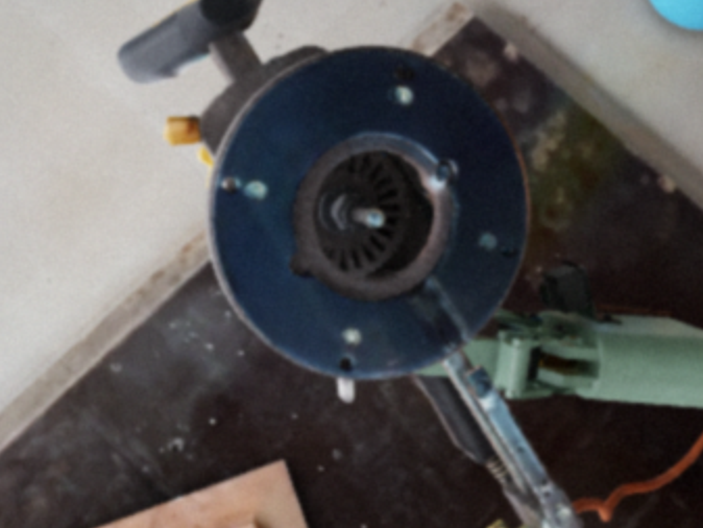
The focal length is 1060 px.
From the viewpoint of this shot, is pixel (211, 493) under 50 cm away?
nope
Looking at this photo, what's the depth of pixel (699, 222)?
101.8 cm
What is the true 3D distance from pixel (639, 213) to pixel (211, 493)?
47.9 cm
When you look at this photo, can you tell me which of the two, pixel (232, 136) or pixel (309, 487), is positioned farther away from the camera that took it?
pixel (309, 487)
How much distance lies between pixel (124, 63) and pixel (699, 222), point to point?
64.0 cm
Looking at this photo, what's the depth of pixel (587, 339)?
62.1 cm
